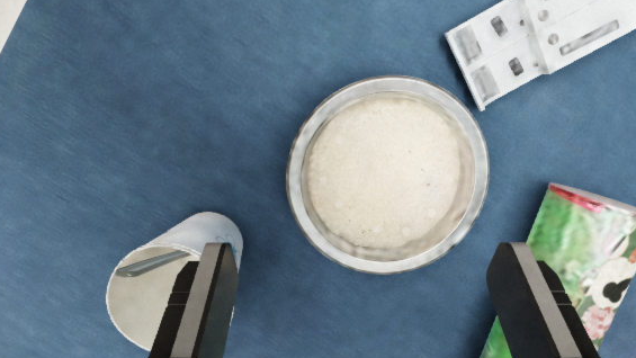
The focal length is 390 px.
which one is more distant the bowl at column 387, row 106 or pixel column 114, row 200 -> Pixel column 114, row 200
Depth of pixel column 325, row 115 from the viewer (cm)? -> 24.6 centimetres
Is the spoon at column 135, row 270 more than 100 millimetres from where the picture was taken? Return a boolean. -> True
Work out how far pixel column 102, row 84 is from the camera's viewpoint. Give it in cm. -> 28.3 centimetres
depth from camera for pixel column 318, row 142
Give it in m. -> 0.265 metres
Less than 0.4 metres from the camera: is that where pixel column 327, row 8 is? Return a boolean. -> True
